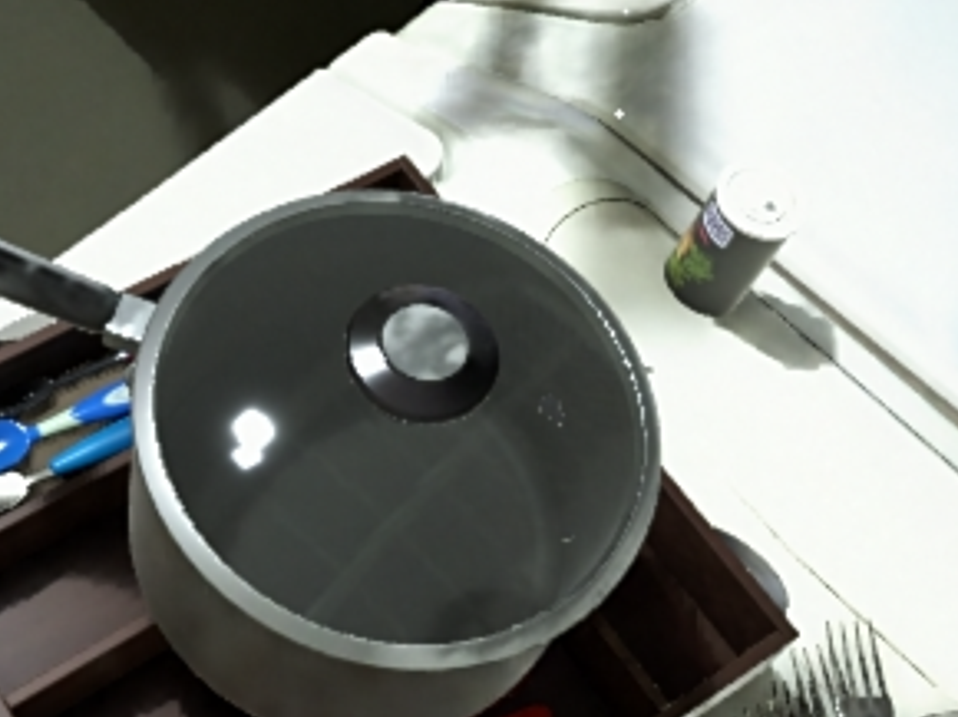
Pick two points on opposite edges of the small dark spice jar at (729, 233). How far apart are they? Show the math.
Real size ≈ 4.0 cm
Edges: (700, 211), (767, 263)
Size in pixels = √((767 - 700)² + (263 - 211)²) = 85 px
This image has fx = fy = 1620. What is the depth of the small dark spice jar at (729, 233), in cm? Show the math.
Distance from the camera = focal length · real size / size in pixels = 1620 · 4.0 / 85 = 76.2 cm
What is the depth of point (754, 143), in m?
0.92
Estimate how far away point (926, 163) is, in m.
0.93
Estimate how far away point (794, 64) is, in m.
0.96
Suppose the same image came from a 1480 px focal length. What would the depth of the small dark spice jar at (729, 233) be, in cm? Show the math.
Distance from the camera = focal length · real size / size in pixels = 1480 · 4.0 / 85 = 69.6 cm
